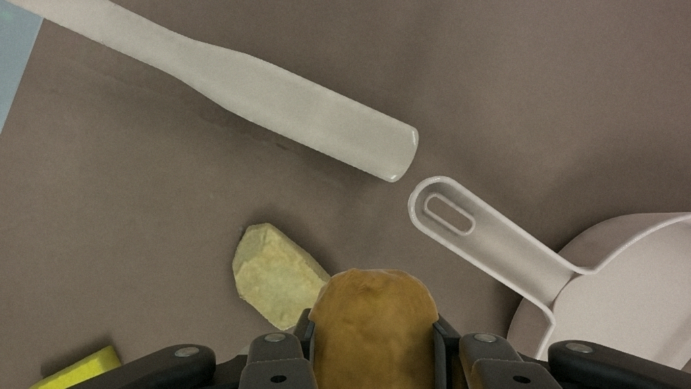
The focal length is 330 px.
Q1. Of pixel (x=52, y=385) and the brush at pixel (x=271, y=98), which has the smaller depth?
A1. the brush at pixel (x=271, y=98)

Q2. How much distance separates the camera from pixel (x=235, y=234)?
A2. ~10.5 inches

Q3. The brush at pixel (x=271, y=98) to pixel (x=58, y=365), how far?
A3. ~11.5 inches

